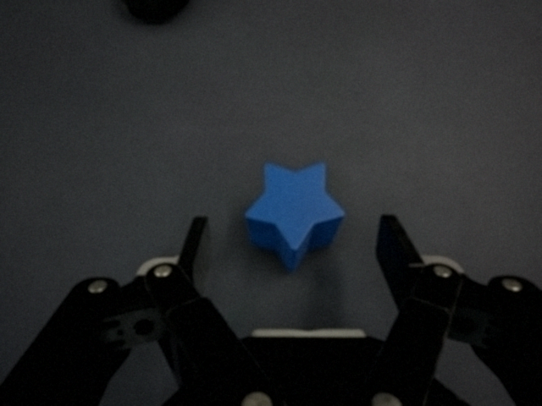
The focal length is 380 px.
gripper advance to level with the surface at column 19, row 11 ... 15.8cm
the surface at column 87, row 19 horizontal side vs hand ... left
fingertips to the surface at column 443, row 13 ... 20.5cm
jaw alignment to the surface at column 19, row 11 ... left by 19.0cm, then up by 8.4cm
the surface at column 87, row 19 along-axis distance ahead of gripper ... 15.1cm
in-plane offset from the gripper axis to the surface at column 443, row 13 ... right by 11.1cm, then up by 8.3cm
